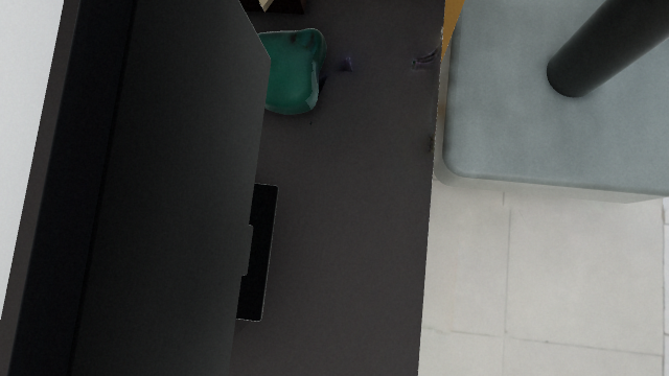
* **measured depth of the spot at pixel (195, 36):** 30.4 cm
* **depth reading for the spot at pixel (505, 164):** 107.3 cm
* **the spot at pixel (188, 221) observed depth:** 32.4 cm
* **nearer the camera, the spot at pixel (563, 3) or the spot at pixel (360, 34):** The spot at pixel (360, 34)
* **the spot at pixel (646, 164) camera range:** 104.6 cm
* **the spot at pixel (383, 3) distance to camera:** 65.9 cm
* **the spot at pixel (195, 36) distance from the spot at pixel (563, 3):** 111.3 cm
